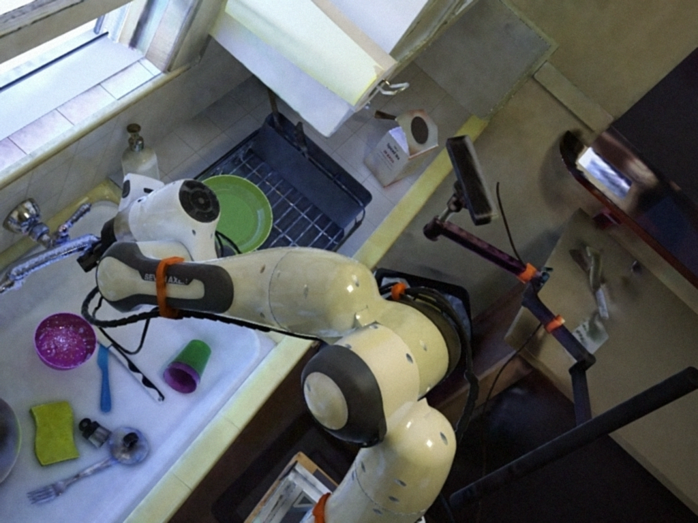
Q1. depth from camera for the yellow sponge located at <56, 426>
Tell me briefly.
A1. Approximately 1.56 m.

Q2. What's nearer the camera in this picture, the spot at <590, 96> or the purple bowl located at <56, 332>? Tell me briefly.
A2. That's the purple bowl located at <56, 332>.

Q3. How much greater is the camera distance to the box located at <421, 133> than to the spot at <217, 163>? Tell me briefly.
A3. Roughly 0.35 m.

